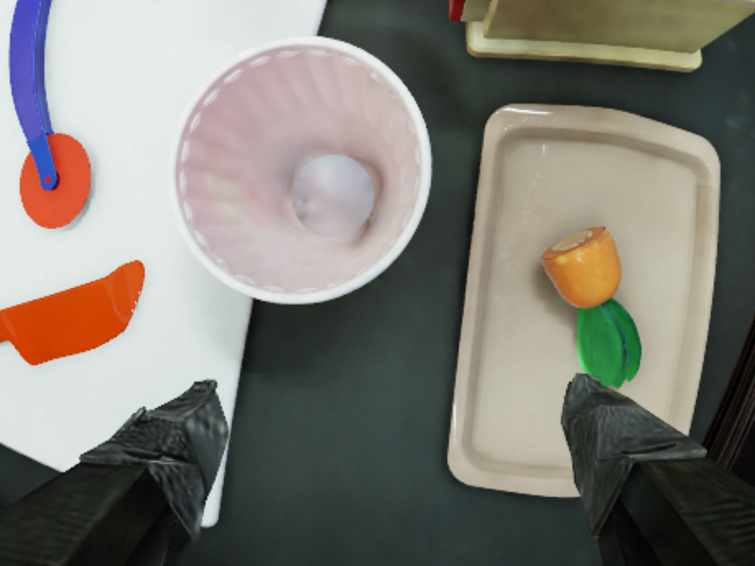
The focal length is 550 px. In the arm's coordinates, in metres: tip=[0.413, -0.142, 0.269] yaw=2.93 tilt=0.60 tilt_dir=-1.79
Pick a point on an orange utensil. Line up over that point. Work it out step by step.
Orange utensil: pixel (91, 321)
Where the gripper would land: (399, 293)
Gap right in the image ≈ -0.188 m
Gap up in the image ≈ -0.019 m
Image right, in the arm's axes = (cos(yaw), sin(yaw)) = (cos(2.93), sin(2.93)) = (-0.978, 0.210)
Image up, in the arm's axes = (-sin(yaw), cos(yaw)) = (-0.210, -0.978)
Move = gap right · image right + gap up · image up = -0.188 · (-0.978, 0.210) + (-0.019) · (-0.210, -0.978) = (0.188, -0.021) m
Target = tip + move = (0.413, -0.142) + (0.188, -0.021) = (0.601, -0.163) m
Distance to move = √(0.188² + (-0.021)²) = 0.189 m
Already lined up (within 0.02 m)? 0.189 ≥ 0.02, so no
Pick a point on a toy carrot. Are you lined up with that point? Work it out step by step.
Toy carrot: pixel (591, 287)
Where the gripper would land: (399, 293)
Gap right in the image ≈ 0.097 m
Gap up in the image ≈ 0.005 m
Image right, in the arm's axes = (cos(yaw), sin(yaw)) = (cos(2.93), sin(2.93)) = (-0.978, 0.210)
Image up, in the arm's axes = (-sin(yaw), cos(yaw)) = (-0.210, -0.978)
Move = gap right · image right + gap up · image up = 0.097 · (-0.978, 0.210) + 0.005 · (-0.210, -0.978) = (-0.096, 0.015) m
Target = tip + move = (0.413, -0.142) + (-0.096, 0.015) = (0.317, -0.127) m
Distance to move = √((-0.096)² + 0.015²) = 0.097 m
Lined up (within 0.02 m)? 0.097 ≥ 0.02, so no
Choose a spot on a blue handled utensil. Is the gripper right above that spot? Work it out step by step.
Blue handled utensil: pixel (55, 163)
Where the gripper would land: (399, 293)
Gap right in the image ≈ -0.213 m
Gap up in the image ≈ 0.078 m
Image right, in the arm's axes = (cos(yaw), sin(yaw)) = (cos(2.93), sin(2.93)) = (-0.978, 0.210)
Image up, in the arm's axes = (-sin(yaw), cos(yaw)) = (-0.210, -0.978)
Move = gap right · image right + gap up · image up = -0.213 · (-0.978, 0.210) + 0.078 · (-0.210, -0.978) = (0.192, -0.121) m
Target = tip + move = (0.413, -0.142) + (0.192, -0.121) = (0.605, -0.263) m
Distance to move = √(0.192² + (-0.121)²) = 0.227 m
Lined up (within 0.02 m)? 0.227 ≥ 0.02, so no
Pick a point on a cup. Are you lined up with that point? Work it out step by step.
Cup: pixel (323, 191)
Where the gripper would land: (399, 293)
Gap right in the image ≈ -0.043 m
Gap up in the image ≈ 0.057 m
Image right, in the arm's axes = (cos(yaw), sin(yaw)) = (cos(2.93), sin(2.93)) = (-0.978, 0.210)
Image up, in the arm's axes = (-sin(yaw), cos(yaw)) = (-0.210, -0.978)
Move = gap right · image right + gap up · image up = -0.043 · (-0.978, 0.210) + 0.057 · (-0.210, -0.978) = (0.030, -0.065) m
Target = tip + move = (0.413, -0.142) + (0.030, -0.065) = (0.443, -0.207) m
Distance to move = √(0.030² + (-0.065)²) = 0.072 m
Lined up (within 0.02 m)? 0.072 ≥ 0.02, so no
